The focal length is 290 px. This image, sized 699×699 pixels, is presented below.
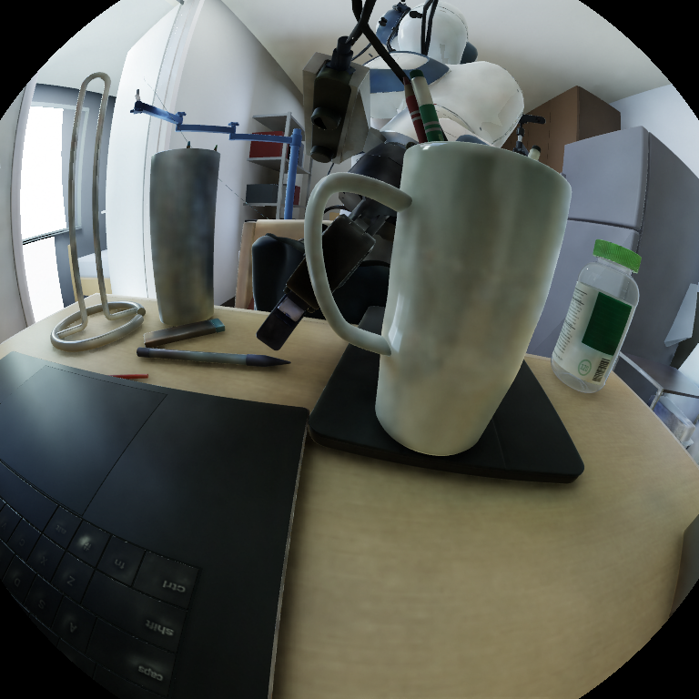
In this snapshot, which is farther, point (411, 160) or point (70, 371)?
point (70, 371)

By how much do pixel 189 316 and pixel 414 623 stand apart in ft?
1.067

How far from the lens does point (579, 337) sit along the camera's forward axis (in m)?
0.236

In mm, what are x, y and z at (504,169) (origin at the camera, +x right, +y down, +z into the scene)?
(55, -64, 78)

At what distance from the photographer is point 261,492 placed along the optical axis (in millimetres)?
114

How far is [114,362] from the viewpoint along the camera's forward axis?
0.204 metres

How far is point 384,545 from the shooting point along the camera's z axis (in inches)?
4.35

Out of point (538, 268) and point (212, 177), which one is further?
point (212, 177)

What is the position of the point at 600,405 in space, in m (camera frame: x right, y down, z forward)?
(0.280, 0.062, 0.231)

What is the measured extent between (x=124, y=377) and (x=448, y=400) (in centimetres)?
23.8

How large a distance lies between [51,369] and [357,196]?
293mm

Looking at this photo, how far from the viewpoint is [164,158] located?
0.196 meters

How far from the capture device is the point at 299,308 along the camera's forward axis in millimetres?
192

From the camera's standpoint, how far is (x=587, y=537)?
0.102 meters

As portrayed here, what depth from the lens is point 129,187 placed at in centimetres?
125.2

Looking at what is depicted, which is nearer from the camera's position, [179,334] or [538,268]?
[538,268]

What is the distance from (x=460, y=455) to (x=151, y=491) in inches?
6.42

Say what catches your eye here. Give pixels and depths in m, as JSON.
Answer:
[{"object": "white mug", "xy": [481, 258], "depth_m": 0.096}, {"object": "side table", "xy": [663, 375], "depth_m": 0.732}, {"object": "metal container", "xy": [189, 187], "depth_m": 0.221}, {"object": "green pencil", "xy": [427, 110], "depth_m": 0.086}, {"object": "dark pen", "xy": [264, 359], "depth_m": 0.230}, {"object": "metal paper towel holder", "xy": [82, 314], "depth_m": 0.235}]
